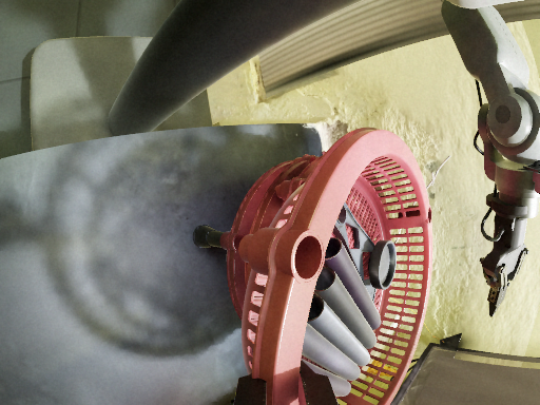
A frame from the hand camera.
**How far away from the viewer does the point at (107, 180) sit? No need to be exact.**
0.31 meters

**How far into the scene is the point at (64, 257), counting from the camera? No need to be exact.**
0.26 meters

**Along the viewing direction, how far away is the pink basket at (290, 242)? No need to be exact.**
0.11 meters

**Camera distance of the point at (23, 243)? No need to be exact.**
0.23 meters

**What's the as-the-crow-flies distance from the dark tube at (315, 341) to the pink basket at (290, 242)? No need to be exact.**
0.12 meters

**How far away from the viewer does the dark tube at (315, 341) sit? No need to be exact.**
0.19 meters

